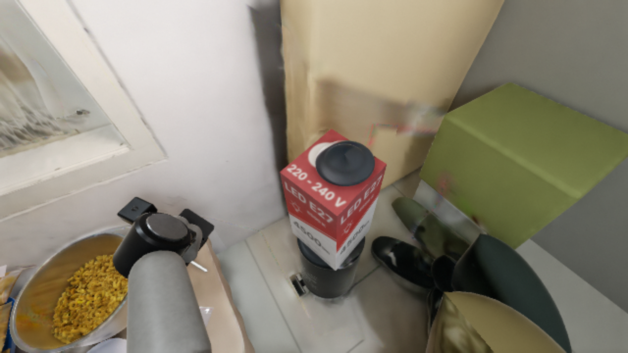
estimated depth of the black pedal bin at pixel (x=313, y=269) - 63.4cm
depth at the green box at pixel (x=479, y=161) - 60.3cm
pixel (x=625, y=165) vs the round black lid at pixel (x=355, y=156) farther - Pixel (x=625, y=165)
the stainless steel bowl at pixel (x=41, y=299) z distance from camera - 49.4cm
sensor-to-pixel (x=369, y=156) distance - 46.2cm
